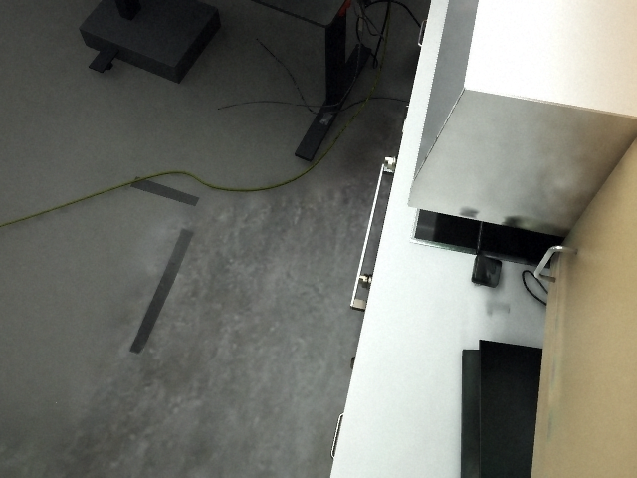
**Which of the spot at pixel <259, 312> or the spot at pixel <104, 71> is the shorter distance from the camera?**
The spot at pixel <259, 312>.

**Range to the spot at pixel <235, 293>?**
8.4 feet.

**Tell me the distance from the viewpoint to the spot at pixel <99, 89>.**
9.8 feet.

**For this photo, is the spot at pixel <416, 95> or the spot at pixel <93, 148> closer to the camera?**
The spot at pixel <416, 95>.

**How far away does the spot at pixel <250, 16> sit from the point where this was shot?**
10.3 feet.

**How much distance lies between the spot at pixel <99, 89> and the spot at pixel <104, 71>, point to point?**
0.3 feet.

